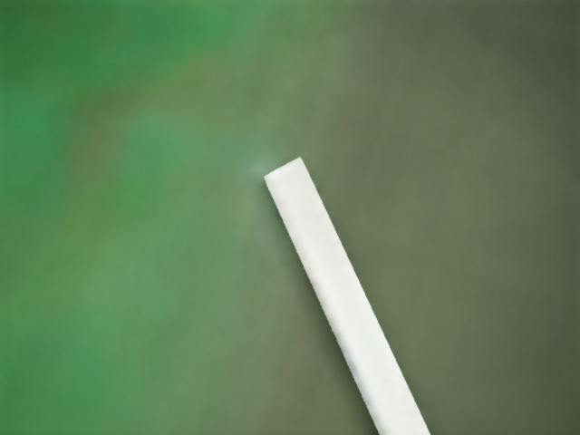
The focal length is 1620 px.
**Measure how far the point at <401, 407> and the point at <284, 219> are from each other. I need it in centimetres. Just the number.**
11.0

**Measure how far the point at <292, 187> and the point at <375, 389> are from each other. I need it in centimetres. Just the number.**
11.5

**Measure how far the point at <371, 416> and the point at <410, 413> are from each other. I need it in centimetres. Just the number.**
1.7

